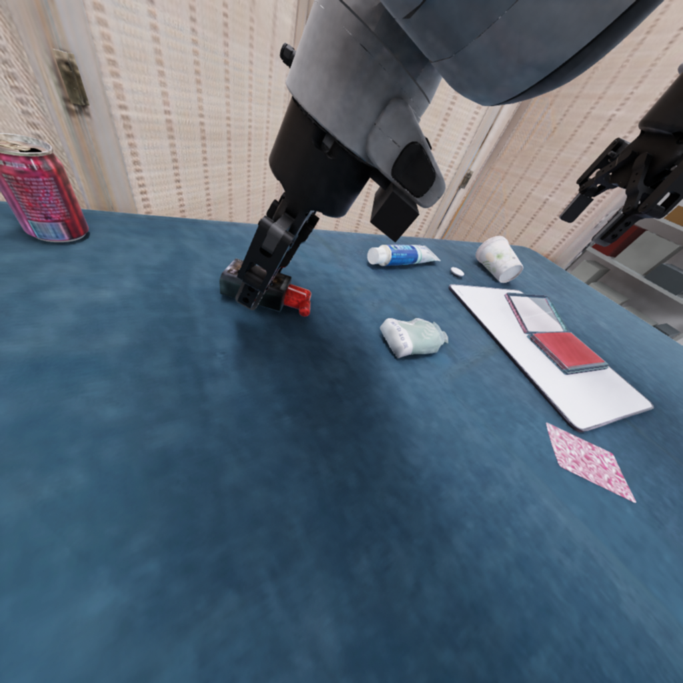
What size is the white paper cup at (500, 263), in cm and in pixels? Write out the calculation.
Real span: about 10.2 cm
Edges: (488, 243), (511, 280)
Apparent span = sqrt((511 - 488)^2 + (280 - 243)^2) = 44 px
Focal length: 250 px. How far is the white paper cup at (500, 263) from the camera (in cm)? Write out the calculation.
Depth = focal length * real span / apparent span = 250 * 10.2 / 44 = 58.0 cm
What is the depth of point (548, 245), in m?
0.87
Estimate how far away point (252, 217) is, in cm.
65.6
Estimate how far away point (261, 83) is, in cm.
49.7
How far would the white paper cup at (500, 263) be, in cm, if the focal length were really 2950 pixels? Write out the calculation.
Depth = focal length * real span / apparent span = 2950 * 10.2 / 44 = 683.9 cm
